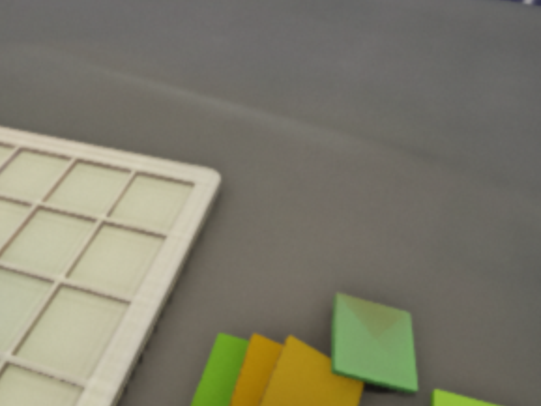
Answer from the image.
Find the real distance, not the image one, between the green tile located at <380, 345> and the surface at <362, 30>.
Around 22.2 centimeters, point to point.
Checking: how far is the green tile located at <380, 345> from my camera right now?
Looks like 12.9 centimeters.
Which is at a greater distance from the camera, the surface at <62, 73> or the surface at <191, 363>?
The surface at <62, 73> is farther.
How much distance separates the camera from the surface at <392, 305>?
It's 14.7 centimeters away.
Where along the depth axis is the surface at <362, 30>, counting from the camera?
Maybe 28.7 centimeters.
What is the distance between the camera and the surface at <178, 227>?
Close to 16.1 centimeters.
